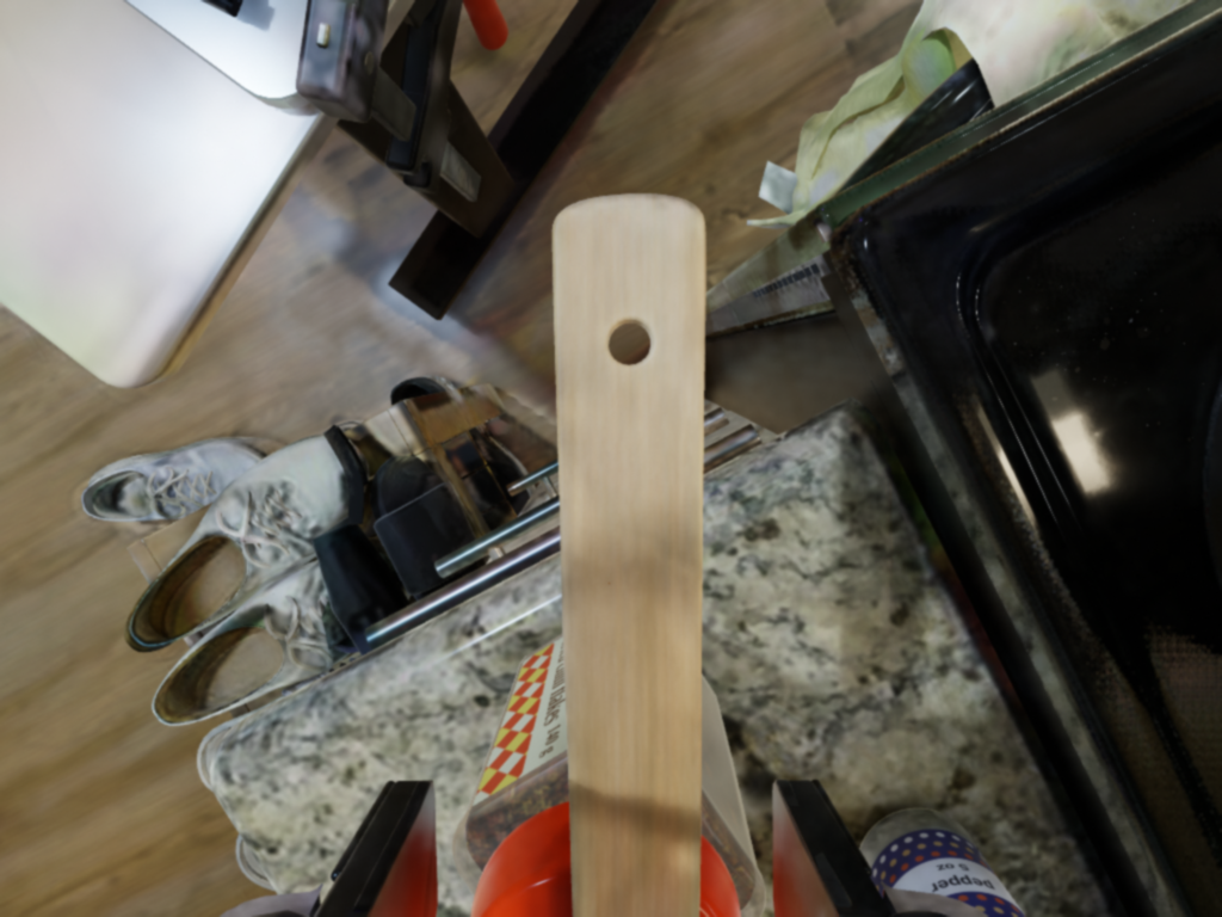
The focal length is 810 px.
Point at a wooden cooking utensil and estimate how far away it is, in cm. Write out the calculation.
Location: (646, 486)
Endpoints: (560, 555), (702, 555)
Apparent size = 702 - 560 = 142 px
Actual size ≈ 2.4 cm
Depth = focal length · actual size / apparent size = 810 · 2.4 / 142 = 13.7 cm
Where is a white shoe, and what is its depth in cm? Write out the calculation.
Location: (289, 640)
Endpoints: (225, 618), (268, 693)
Apparent size = √((268 - 225)² + (693 - 618)²) = 86 px
Actual size ≈ 6.9 cm
Depth = focal length · actual size / apparent size = 810 · 6.9 / 86 = 65.0 cm
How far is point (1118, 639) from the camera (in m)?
0.23
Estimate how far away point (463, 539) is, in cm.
62.2
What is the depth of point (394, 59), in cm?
49.8
